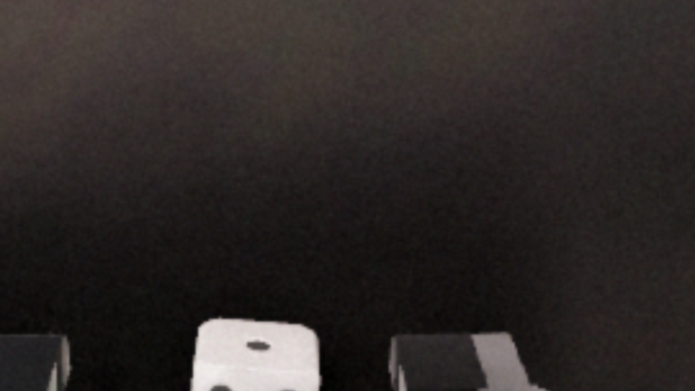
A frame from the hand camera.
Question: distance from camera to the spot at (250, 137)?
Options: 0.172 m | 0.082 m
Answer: 0.172 m

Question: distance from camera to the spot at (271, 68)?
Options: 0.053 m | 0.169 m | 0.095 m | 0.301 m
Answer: 0.169 m

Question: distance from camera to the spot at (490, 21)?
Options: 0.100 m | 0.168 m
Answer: 0.168 m

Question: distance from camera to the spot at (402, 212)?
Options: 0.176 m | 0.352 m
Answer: 0.176 m

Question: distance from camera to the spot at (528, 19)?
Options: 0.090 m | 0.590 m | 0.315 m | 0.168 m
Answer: 0.168 m

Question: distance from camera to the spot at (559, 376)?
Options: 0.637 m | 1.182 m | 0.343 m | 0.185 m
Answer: 0.185 m

